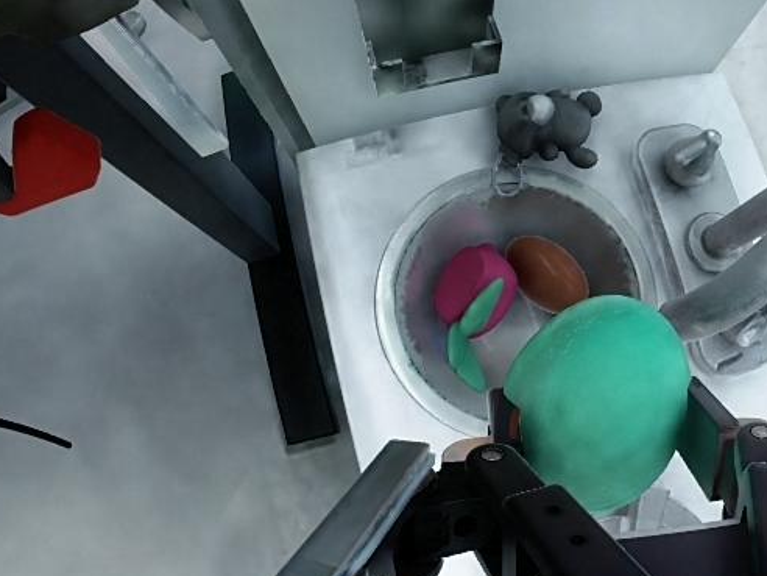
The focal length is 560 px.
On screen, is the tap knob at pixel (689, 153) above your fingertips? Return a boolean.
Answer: True.
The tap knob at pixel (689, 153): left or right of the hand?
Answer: Measured against the claw, the tap knob at pixel (689, 153) lies right.
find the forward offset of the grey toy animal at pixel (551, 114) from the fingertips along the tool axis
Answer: The along-axis distance from the fingertips to the grey toy animal at pixel (551, 114) works out to 6.5 in.
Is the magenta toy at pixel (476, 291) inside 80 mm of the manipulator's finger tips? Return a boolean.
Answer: false
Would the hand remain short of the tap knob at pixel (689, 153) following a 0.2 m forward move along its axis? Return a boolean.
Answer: false
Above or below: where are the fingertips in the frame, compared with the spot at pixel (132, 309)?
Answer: The fingertips appear below the spot at pixel (132, 309) in the frame.
